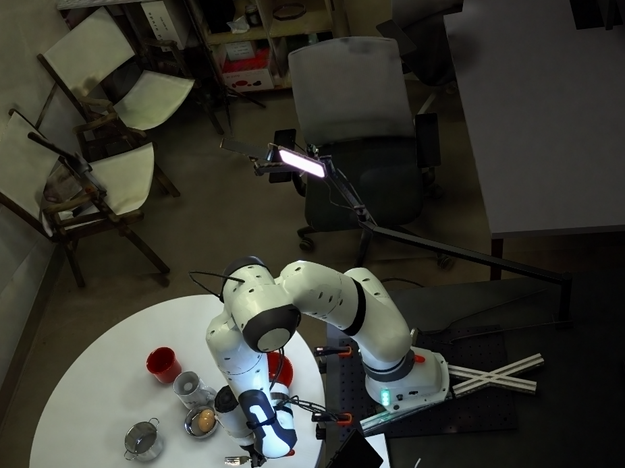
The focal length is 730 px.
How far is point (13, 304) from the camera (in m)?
3.29
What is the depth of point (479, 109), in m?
2.77
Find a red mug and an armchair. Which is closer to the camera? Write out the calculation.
Red mug: at (159, 363), depth ≈ 229.4 cm
Armchair: at (17, 157), depth ≈ 326.4 cm
Comparison: 229.4 < 326.4
Answer: red mug
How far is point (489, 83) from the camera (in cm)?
285.4
